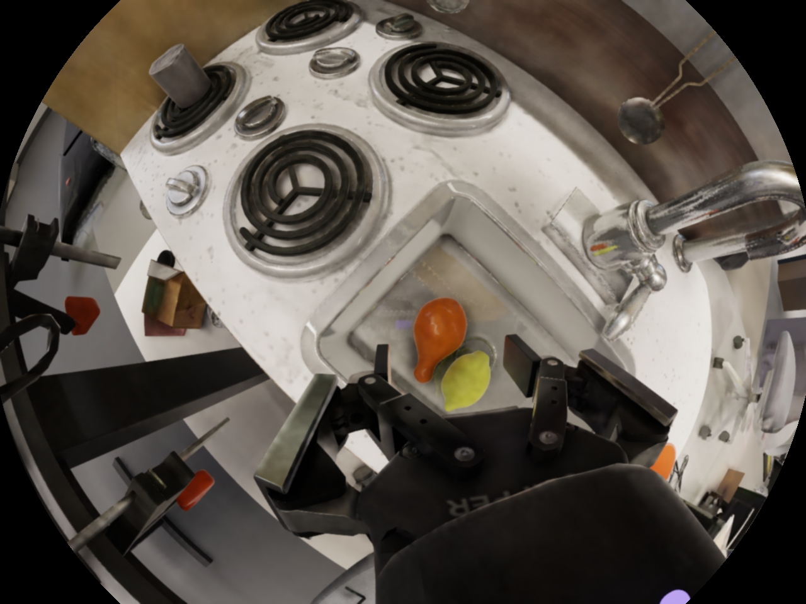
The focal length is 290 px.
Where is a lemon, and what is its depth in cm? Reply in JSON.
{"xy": [470, 381], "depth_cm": 22.2}
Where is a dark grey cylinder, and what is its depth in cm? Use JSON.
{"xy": [183, 83], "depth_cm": 15.4}
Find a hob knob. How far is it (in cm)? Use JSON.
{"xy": [261, 114], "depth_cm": 19.2}
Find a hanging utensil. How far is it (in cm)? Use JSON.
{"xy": [632, 114], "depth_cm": 13.3}
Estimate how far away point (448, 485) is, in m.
0.06
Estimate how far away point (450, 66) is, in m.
0.20
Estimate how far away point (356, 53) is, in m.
0.21
